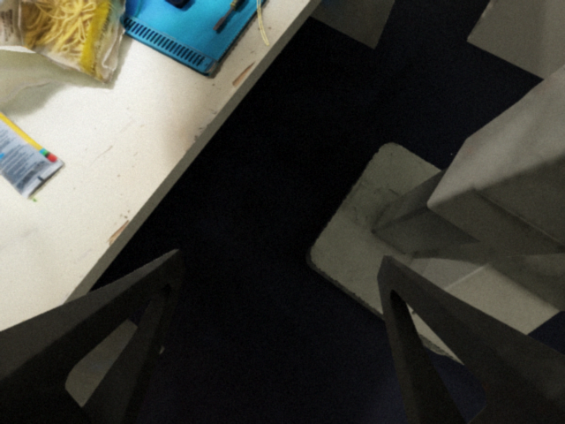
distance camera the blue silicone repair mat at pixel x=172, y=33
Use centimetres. 35.1 centimetres
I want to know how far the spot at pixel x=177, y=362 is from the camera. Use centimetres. 95.3 centimetres
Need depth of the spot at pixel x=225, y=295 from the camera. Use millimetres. 1004 millimetres
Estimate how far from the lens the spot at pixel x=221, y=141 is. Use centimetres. 114.9 centimetres
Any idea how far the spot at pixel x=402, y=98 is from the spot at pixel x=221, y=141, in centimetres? 85.5 centimetres
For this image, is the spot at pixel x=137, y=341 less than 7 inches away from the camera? Yes
